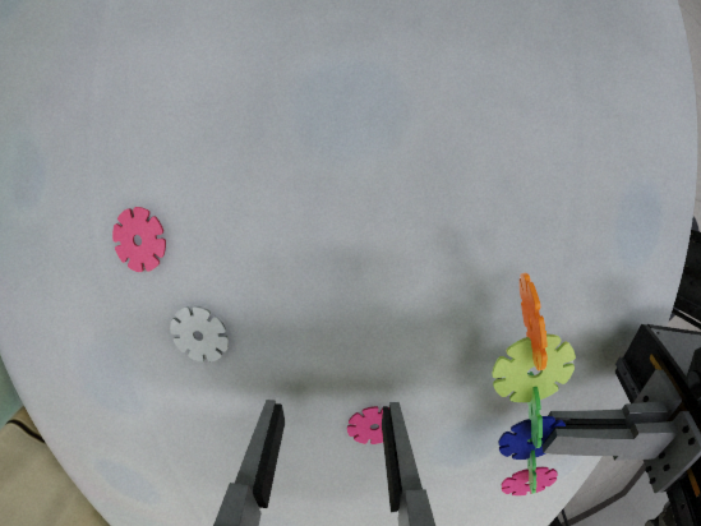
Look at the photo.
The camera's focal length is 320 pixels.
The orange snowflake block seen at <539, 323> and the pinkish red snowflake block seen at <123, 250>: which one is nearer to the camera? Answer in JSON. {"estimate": "orange snowflake block"}
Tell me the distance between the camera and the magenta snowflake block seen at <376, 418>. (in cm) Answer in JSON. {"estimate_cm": 16.7}
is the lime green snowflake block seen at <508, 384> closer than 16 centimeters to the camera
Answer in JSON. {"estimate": true}
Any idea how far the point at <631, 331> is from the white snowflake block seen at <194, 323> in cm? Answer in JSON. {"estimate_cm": 30.0}
